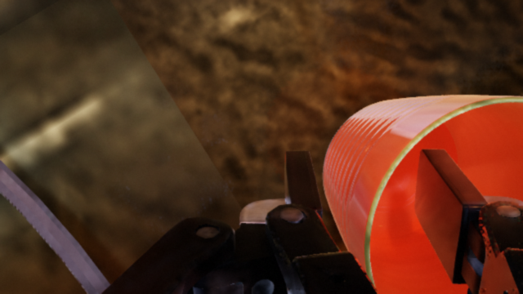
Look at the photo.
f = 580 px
To aim the arm at the long thin strip, jog it 9.0 centimeters left and 2.8 centimeters down.
The depth of the long thin strip is 18.7 centimeters.
My fingers reach the spot at pixel [107, 73] once I move 8.6 centimeters left, 1.9 centimeters up and 5.5 centimeters forward.
The approach depth from the fingertips to the spot at pixel [107, 125] is about 5.1 centimeters.
The approach-axis offset between the TCP and the spot at pixel [243, 175] is 5.3 centimeters.
